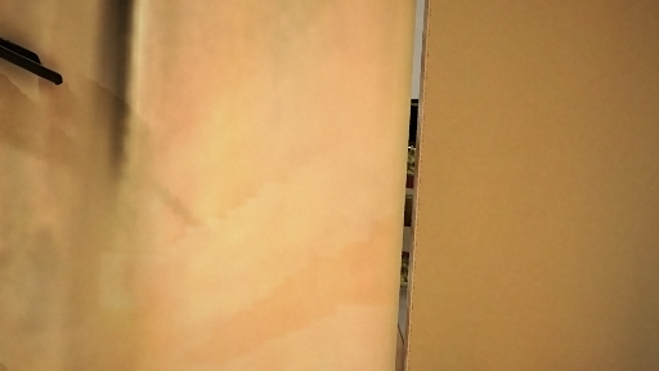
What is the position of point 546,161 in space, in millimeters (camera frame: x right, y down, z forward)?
(99, -11, 723)

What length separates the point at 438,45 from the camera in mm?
712

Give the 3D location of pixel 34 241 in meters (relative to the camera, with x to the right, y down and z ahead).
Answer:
(-0.136, 0.026, 0.726)

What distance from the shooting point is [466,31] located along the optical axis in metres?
0.712

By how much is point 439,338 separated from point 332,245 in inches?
2.60

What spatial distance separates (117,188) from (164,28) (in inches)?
3.00

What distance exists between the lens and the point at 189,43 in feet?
2.343

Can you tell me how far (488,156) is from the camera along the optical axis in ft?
2.368

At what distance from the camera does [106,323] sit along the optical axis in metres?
0.735

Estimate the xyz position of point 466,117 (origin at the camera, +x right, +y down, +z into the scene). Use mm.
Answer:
(62, -31, 718)

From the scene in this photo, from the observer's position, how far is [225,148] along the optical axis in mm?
723

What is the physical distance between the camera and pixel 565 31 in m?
0.713

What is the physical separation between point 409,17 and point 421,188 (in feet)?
0.256

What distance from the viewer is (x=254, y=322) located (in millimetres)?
738

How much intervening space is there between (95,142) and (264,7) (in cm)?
9.8

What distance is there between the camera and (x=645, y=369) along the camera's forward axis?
74.2cm

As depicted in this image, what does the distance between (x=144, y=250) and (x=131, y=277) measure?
1.4 centimetres

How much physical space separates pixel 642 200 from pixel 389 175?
0.385 ft
